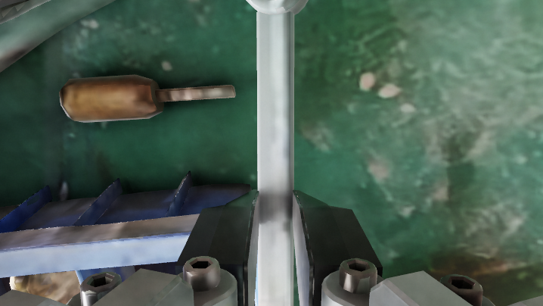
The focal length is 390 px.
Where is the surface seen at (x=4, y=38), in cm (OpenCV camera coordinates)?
(-16.0, -6.9, 23.8)

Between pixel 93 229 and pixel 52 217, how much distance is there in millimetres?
77

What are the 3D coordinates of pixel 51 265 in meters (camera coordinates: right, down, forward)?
(-0.111, 0.056, 0.198)

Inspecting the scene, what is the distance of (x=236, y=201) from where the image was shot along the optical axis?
98mm

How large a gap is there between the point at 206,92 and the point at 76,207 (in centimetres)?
12.5

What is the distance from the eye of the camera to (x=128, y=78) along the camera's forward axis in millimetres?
253

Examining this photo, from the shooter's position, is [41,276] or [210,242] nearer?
[210,242]

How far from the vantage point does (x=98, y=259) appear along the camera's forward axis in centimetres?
19.7

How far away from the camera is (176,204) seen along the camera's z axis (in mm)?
246

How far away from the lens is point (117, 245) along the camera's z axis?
19.5 cm

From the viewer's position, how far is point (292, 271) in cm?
12.3

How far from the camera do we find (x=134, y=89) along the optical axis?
0.247 meters

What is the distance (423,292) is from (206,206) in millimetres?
221

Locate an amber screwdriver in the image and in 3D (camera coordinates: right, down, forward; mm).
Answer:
(120,103), at (-94, -31, 246)

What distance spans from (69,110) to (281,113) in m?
0.185

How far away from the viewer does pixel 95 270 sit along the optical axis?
246 millimetres

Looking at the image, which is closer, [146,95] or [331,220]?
[331,220]

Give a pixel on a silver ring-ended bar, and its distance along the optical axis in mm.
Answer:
(279, 148), 116 mm

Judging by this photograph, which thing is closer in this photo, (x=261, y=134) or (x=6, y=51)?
(x=261, y=134)
